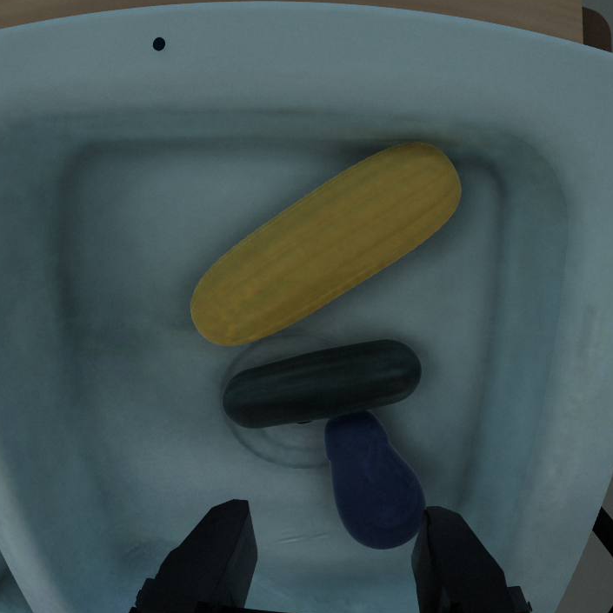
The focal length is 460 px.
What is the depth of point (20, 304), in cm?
12.9
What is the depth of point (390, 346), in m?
0.15
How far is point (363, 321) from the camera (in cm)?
16.7
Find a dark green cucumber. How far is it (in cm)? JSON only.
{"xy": [372, 372], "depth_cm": 14.7}
